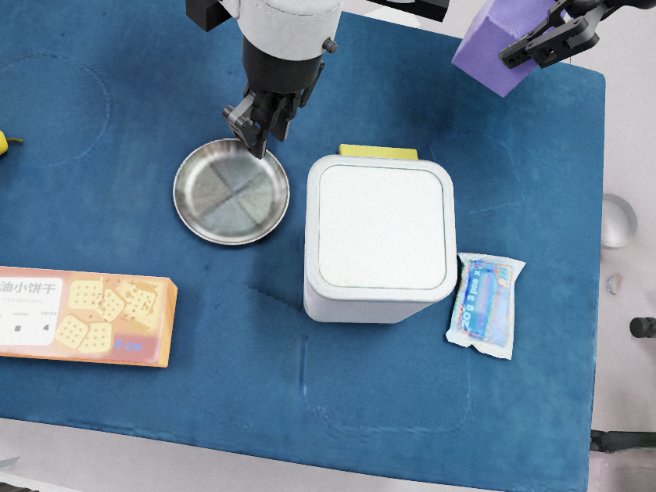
[request] In this image, is the white bin at (385, 254) narrower than 7.7 cm?
[reply] No.
[request] In three-dimensional space, how far apart are the purple cube at (506, 12) and the white bin at (385, 254)? Roughly is fine.
[reply] approx 26 cm
[request] Camera-wise, the steel plate at (209, 184) or the white bin at (385, 254), which is closer?
[reply] The white bin sits closer.
